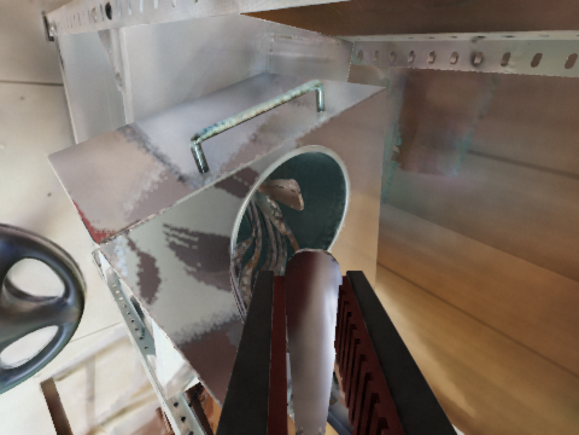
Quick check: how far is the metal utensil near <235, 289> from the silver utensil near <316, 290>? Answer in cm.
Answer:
roughly 8.7 centimetres
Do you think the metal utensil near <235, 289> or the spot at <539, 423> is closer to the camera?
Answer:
the metal utensil near <235, 289>
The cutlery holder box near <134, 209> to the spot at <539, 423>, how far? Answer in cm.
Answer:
roughly 50.6 centimetres
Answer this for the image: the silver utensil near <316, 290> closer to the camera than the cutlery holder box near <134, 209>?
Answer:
yes
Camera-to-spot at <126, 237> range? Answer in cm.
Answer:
roughly 13.9 centimetres
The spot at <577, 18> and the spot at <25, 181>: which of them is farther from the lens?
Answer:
the spot at <25, 181>
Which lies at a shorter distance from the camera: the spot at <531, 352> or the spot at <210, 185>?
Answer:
the spot at <210, 185>
